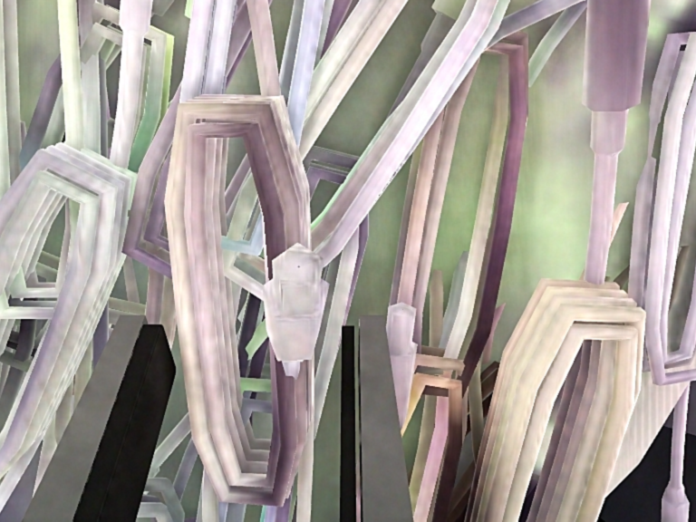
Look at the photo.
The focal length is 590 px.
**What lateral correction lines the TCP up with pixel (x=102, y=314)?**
3.3 cm left

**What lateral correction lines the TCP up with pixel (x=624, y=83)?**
5.2 cm right

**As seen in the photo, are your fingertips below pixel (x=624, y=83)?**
yes

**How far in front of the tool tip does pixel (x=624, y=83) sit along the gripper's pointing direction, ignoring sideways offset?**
0.9 cm

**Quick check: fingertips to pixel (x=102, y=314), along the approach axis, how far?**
1.6 cm

